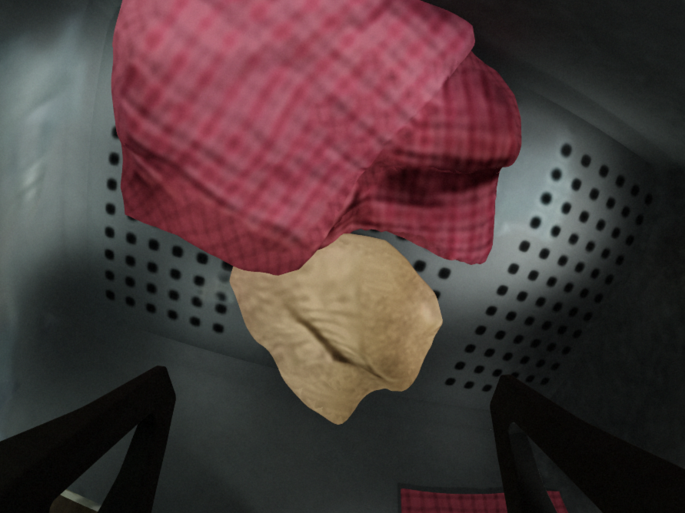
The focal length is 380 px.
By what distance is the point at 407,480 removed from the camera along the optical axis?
0.536 ft

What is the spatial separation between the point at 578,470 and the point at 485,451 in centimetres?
15.2

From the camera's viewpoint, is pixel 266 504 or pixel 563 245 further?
pixel 563 245

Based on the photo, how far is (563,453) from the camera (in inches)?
2.54

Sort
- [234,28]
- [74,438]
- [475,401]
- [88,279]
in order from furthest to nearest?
[475,401] → [88,279] → [234,28] → [74,438]

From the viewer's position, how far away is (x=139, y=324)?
0.181 m

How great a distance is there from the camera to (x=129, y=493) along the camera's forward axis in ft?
0.248

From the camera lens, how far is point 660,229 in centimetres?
15.4

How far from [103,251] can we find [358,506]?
174mm

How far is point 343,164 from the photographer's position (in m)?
0.126

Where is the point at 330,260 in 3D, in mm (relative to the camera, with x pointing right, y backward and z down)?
(-5, -148, 2)

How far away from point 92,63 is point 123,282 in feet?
0.354

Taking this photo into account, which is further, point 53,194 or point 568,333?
point 568,333

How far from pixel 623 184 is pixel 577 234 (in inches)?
1.42

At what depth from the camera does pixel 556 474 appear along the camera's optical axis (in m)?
0.178

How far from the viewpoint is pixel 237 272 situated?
6.21 inches

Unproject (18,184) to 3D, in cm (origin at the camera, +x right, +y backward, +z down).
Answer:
(-13.0, -11.1, -3.0)

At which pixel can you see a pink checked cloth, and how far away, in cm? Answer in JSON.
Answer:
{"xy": [234, 99], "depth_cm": 9.6}
